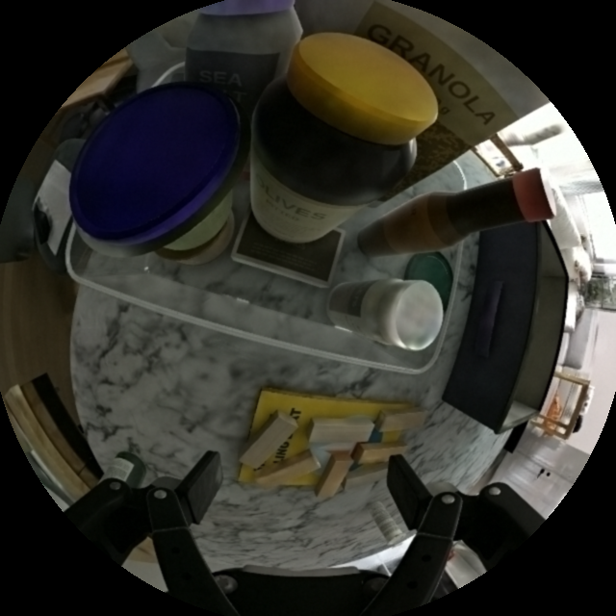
The yellow lid jar at x=335, y=176 lies at roughly 6.5 cm from the camera.
Relative to the camera, the red cap bottle at x=498, y=198 sits at a depth of 6.7 cm.
The actual distance between the yellow lid jar at x=335, y=176 and the red cap bottle at x=498, y=198 is close to 8.1 cm.
The picture puts the blue lid tub at x=208, y=226 at a depth of 10.8 cm.
As the crow flies, the open box at x=522, y=313 to the blue lid tub at x=208, y=226 is 33.0 cm.
